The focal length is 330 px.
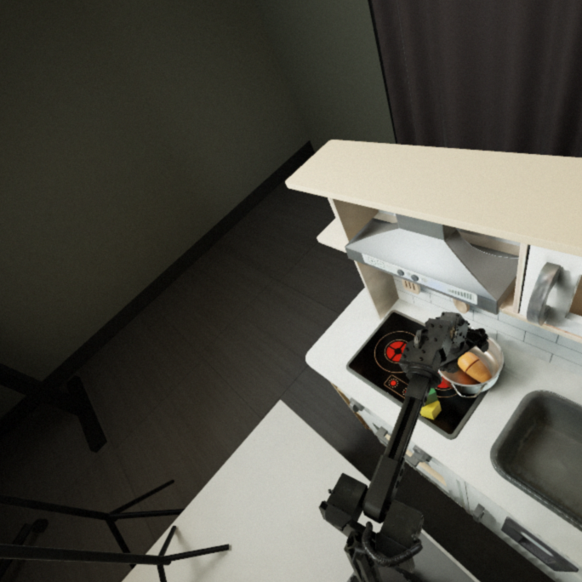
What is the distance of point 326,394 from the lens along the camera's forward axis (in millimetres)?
1354

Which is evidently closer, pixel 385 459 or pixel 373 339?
pixel 385 459

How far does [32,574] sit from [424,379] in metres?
1.936

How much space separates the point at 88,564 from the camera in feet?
4.340

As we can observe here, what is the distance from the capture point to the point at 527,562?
0.776 m

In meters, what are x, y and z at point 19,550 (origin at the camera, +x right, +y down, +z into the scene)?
(-0.386, 0.380, 0.483)

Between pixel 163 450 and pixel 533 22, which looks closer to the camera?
pixel 533 22

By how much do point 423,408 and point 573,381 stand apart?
266 millimetres

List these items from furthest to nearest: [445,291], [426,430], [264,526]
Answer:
[264,526], [426,430], [445,291]

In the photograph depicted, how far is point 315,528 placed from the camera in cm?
67.9

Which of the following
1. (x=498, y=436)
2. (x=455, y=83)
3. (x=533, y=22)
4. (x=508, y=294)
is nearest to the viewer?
(x=508, y=294)

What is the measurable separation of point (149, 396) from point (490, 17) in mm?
2041

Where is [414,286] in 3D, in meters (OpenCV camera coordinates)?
(0.269, -0.004, 0.689)

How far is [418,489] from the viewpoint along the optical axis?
990 millimetres

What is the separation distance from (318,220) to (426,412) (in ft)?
5.673

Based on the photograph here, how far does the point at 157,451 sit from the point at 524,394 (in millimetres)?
1530

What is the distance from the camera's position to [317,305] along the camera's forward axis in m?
1.706

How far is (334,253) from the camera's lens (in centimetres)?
190.7

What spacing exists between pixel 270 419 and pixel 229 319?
3.543 ft

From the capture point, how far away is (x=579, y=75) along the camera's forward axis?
870 millimetres

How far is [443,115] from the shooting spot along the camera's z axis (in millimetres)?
1194

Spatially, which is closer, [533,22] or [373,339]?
[373,339]

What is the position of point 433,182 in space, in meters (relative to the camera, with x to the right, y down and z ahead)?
(0.188, -0.135, 0.429)
